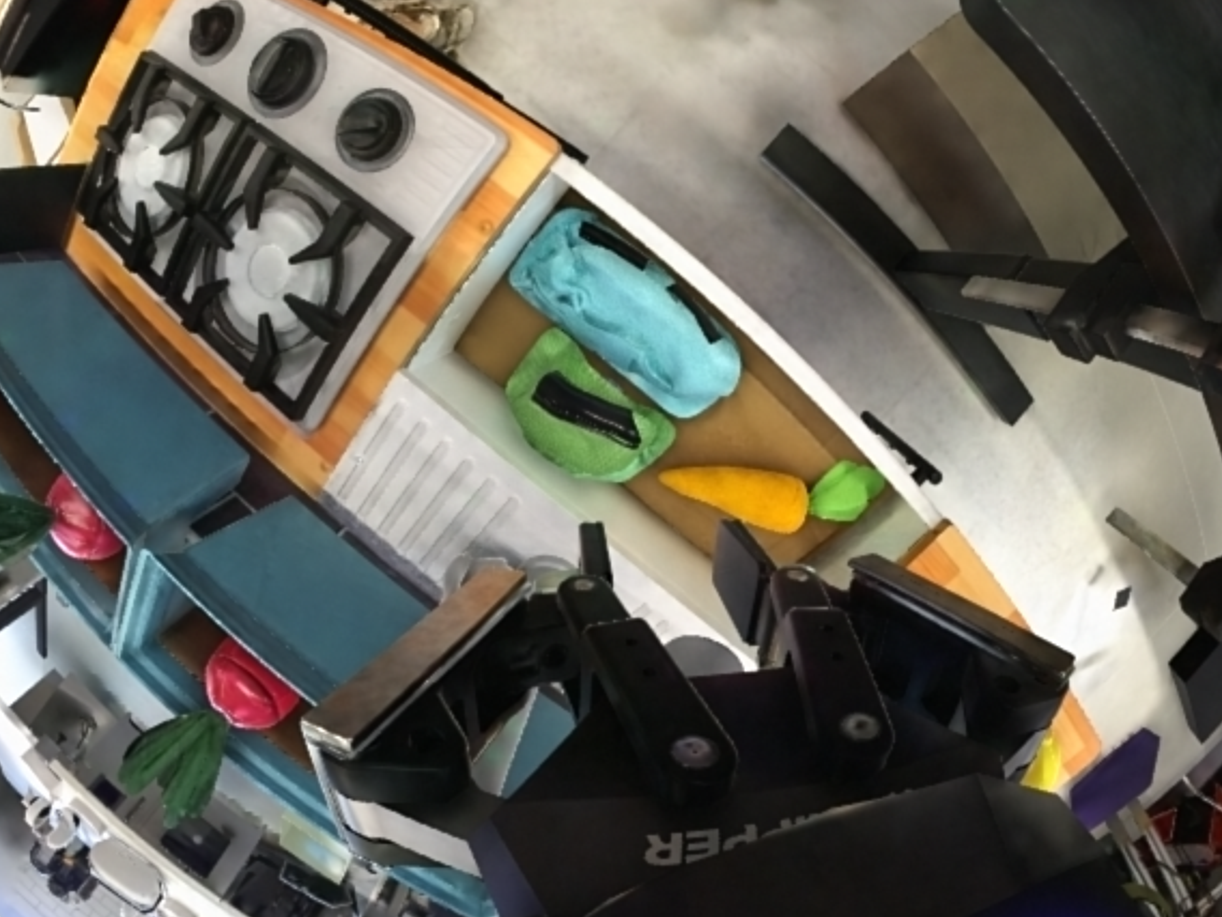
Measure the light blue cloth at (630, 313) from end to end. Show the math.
Actual size ≈ 16.6 cm
Edges: (536, 237), (729, 393)
Apparent size = sqrt((729 - 536)^2 + (393 - 237)^2) = 248 px
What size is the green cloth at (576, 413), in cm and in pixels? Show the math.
Actual size ≈ 11.8 cm
Edges: (518, 365), (642, 468)
Apparent size = sqrt((642 - 518)^2 + (468 - 365)^2) = 161 px
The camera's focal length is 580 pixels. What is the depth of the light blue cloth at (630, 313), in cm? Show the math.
Depth = focal length * actual size / apparent size = 580 * 16.6 / 248 = 38.8 cm
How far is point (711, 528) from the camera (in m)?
0.439
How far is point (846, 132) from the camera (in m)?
0.682
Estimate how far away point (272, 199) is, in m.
0.296
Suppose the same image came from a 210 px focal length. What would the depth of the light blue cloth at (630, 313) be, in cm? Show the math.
Depth = focal length * actual size / apparent size = 210 * 16.6 / 248 = 14.1 cm
